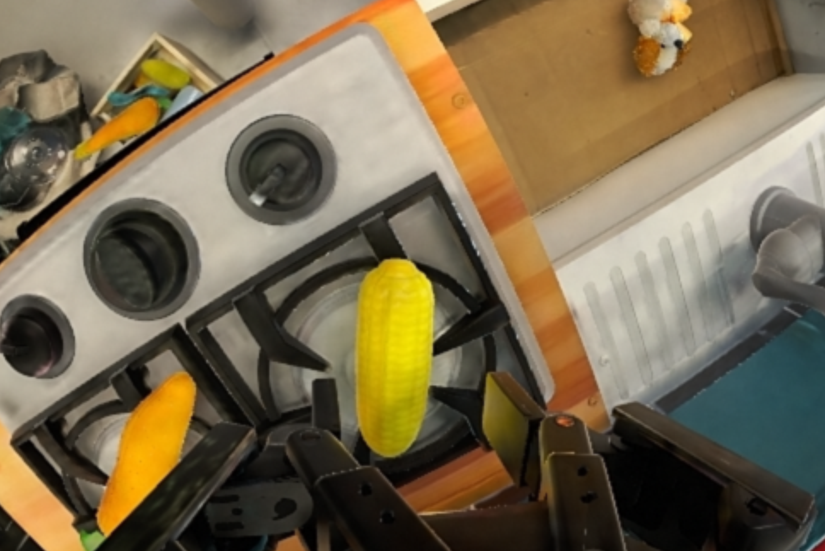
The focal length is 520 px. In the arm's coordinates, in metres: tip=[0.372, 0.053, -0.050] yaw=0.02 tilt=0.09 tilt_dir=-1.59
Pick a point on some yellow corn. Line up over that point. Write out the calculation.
Yellow corn: pixel (384, 417)
Going straight down, the gripper lands at: (395, 353)
Error right in the picture ≈ -0.004 m
Error up in the picture ≈ -0.030 m
Picture right, in the arm's axes = (cos(yaw), sin(yaw)) = (cos(0.02), sin(0.02)) = (1.000, 0.020)
Picture up, in the arm's axes = (-sin(yaw), cos(yaw)) = (-0.020, 1.000)
Move = error right × picture right + error up × picture up = -0.004 × (1.000, 0.020) + (-0.030) × (-0.020, 1.000) = (-0.003, -0.030) m
New position = tip + move = (0.372, 0.053) + (-0.003, -0.030) = (0.369, 0.023) m
Length of the move = √((-0.003)² + (-0.030)²) = 0.030 m
Lined up to begin with (within 0.02 m)? 0.030 ≥ 0.02, so no
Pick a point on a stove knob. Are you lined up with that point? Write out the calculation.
Stove knob: pixel (126, 255)
Going straight down, the gripper lands at: (395, 353)
Error right in the picture ≈ -0.112 m
Error up in the picture ≈ 0.036 m
Picture right, in the arm's axes = (cos(yaw), sin(yaw)) = (cos(0.02), sin(0.02)) = (1.000, 0.020)
Picture up, in the arm's axes = (-sin(yaw), cos(yaw)) = (-0.020, 1.000)
Move = error right × picture right + error up × picture up = -0.112 × (1.000, 0.020) + 0.036 × (-0.020, 1.000) = (-0.113, 0.034) m
New position = tip + move = (0.372, 0.053) + (-0.113, 0.034) = (0.259, 0.087) m
Length of the move = √((-0.113)² + 0.034²) = 0.118 m
Lined up (within 0.02 m)? 0.118 ≥ 0.02, so no
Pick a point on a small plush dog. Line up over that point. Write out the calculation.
Small plush dog: pixel (658, 24)
Going straight down, the gripper lands at: (395, 353)
Error right in the picture ≈ 0.196 m
Error up in the picture ≈ 0.173 m
Picture right, in the arm's axes = (cos(yaw), sin(yaw)) = (cos(0.02), sin(0.02)) = (1.000, 0.020)
Picture up, in the arm's axes = (-sin(yaw), cos(yaw)) = (-0.020, 1.000)
Move = error right × picture right + error up × picture up = 0.196 × (1.000, 0.020) + 0.173 × (-0.020, 1.000) = (0.193, 0.177) m
New position = tip + move = (0.372, 0.053) + (0.193, 0.177) = (0.565, 0.230) m
Length of the move = √(0.193² + 0.177²) = 0.262 m
Lined up to begin with (within 0.02 m)? 0.262 ≥ 0.02, so no
